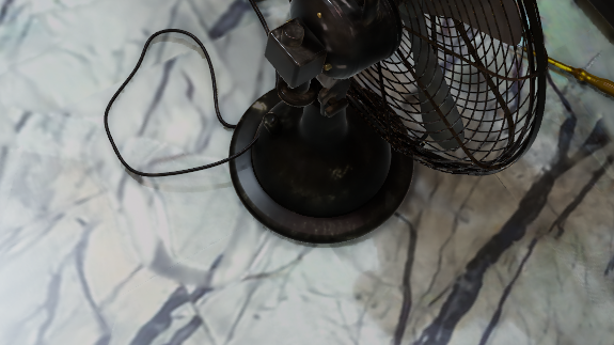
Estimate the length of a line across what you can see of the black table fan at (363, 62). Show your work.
Actual size ≈ 30.8 cm
Edges: (265, 47), (545, 90)
Apparent size = √((545 − 265)² + (90 − 47)²) = 283 px
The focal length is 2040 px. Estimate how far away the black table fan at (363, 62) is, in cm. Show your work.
Distance from the camera = focal length × actual size / apparent size = 2040 × 30.8 / 283 = 222.0 cm
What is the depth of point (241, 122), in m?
2.578
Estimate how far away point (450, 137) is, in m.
2.362
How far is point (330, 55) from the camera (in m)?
2.226
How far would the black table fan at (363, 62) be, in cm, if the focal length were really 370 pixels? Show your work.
Distance from the camera = focal length × actual size / apparent size = 370 × 30.8 / 283 = 40.3 cm
